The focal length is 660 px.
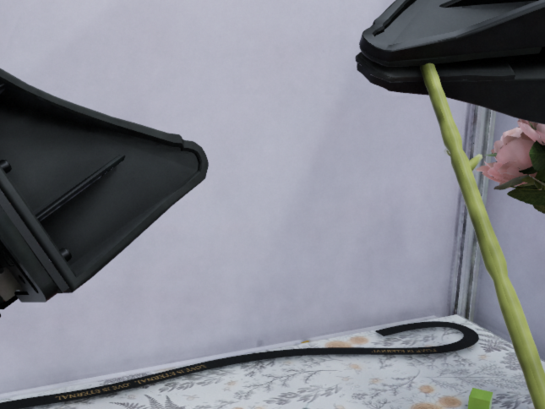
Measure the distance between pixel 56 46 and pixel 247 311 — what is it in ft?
1.473

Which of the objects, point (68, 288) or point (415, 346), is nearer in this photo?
point (68, 288)

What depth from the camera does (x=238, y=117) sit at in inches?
35.79

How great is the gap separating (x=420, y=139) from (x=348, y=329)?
32.4cm

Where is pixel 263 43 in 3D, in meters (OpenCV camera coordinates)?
(-0.012, -0.217, 0.901)

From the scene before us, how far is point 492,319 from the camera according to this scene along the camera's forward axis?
1.099 meters

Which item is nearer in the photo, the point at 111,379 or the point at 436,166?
the point at 111,379

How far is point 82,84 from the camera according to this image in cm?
81.4

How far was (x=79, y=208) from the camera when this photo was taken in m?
0.229

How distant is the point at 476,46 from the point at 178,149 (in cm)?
11.5

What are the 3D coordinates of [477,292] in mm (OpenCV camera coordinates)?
(351, 151, 1126)

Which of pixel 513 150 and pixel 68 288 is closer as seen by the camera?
pixel 68 288

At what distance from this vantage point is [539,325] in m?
1.005

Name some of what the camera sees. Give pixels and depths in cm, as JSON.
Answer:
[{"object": "pink flowers", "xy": [515, 152], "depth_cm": 56.9}]

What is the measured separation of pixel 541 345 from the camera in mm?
1004

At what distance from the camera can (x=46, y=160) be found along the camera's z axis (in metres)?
0.225

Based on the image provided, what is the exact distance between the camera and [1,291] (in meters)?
0.210
